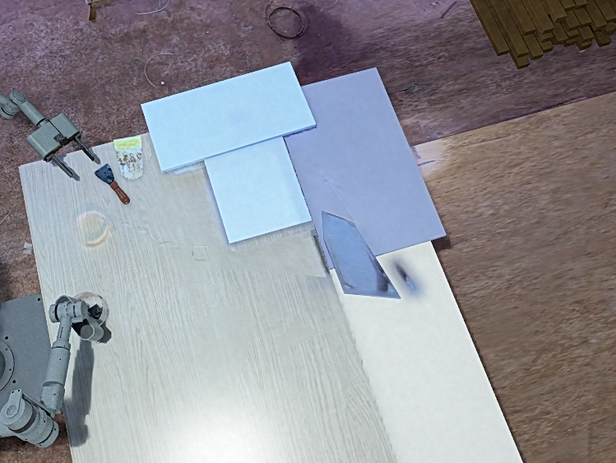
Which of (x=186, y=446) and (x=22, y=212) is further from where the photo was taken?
(x=22, y=212)

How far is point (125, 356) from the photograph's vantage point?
6.981 feet

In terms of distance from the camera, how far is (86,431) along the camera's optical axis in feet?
6.704

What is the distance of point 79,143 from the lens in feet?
7.180

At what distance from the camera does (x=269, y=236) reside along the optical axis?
2.298 metres

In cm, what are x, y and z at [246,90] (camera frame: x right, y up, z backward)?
(-23.2, 53.0, -244.7)

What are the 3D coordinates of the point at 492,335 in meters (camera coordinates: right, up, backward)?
(0.878, -0.496, -3.228)

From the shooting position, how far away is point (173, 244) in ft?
7.431

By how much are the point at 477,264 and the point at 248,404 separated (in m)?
1.654

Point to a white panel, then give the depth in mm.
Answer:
(190,120), 2389 mm

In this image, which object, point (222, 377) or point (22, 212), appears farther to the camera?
point (22, 212)

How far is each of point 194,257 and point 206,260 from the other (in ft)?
0.146

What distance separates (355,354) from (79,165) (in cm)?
118.6

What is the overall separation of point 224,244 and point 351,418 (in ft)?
2.334

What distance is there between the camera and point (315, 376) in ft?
7.060

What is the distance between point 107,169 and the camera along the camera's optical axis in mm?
2333

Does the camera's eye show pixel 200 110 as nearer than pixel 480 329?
Yes

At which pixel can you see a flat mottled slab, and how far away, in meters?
[133, 170], 2.343 meters

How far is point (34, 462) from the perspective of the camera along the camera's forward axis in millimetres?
2879
